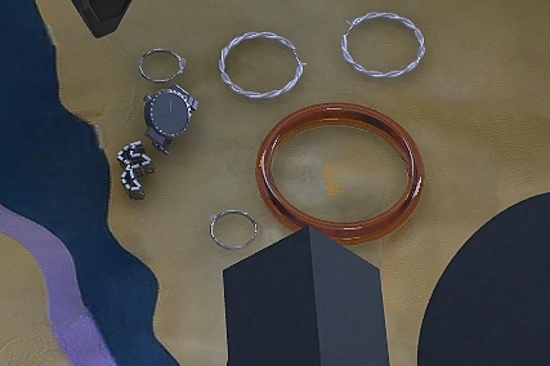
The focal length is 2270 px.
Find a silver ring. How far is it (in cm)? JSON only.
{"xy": [171, 79], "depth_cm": 103.7}
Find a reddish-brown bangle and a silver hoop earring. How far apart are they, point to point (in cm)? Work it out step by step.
Reddish-brown bangle: at (360, 230), depth ~ 97.8 cm
Silver hoop earring: at (251, 93), depth ~ 103.1 cm
Difference across the image ~ 7.8 cm
Depth difference = 103.1 - 97.8 = 5.3 cm
Distance = sqrt(difference across the image**2 + depth difference**2) = sqrt(7.8**2 + 5.3**2) = 9.4 cm
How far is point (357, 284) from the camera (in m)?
0.499
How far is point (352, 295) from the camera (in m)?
0.495
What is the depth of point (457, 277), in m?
0.465
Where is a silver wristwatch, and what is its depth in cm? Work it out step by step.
Location: (162, 106)
Opposite edges: (143, 98), (185, 131)
Size in the image = sqrt((185 - 143)**2 + (131 - 98)**2) = 53 px
Real size ~ 2.4 cm
Depth = focal length * real size / size in the image = 2270 * 2.4 / 53 = 102.8 cm
